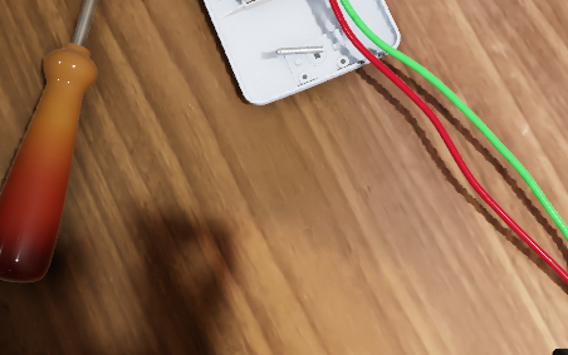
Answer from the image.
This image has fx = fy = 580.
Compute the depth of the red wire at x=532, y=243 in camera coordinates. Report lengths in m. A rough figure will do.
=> About 0.25 m
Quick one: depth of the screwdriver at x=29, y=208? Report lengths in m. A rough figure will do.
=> About 0.26 m
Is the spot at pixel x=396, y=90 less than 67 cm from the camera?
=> Yes
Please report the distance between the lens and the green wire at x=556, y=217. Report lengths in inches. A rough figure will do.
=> About 10 in
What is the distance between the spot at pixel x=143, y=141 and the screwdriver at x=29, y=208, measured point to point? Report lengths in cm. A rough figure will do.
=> About 6 cm
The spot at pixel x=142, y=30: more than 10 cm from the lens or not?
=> Yes
